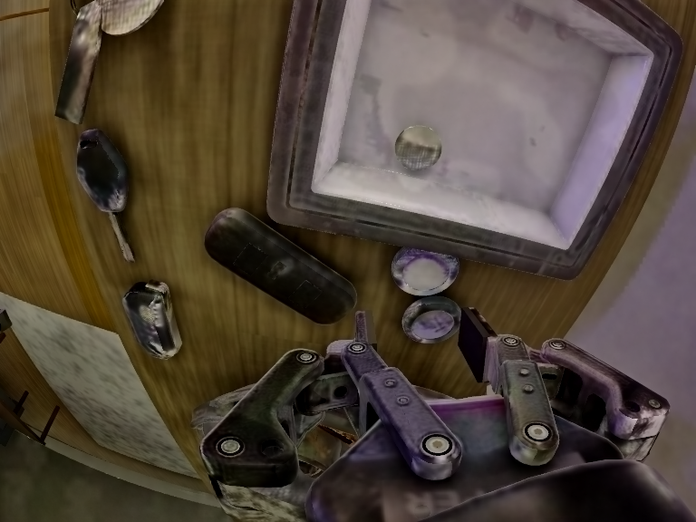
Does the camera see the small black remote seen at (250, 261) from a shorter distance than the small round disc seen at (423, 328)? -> Yes
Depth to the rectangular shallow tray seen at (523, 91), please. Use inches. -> 5.0 inches
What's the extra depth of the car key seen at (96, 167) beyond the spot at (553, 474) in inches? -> 4.3 inches
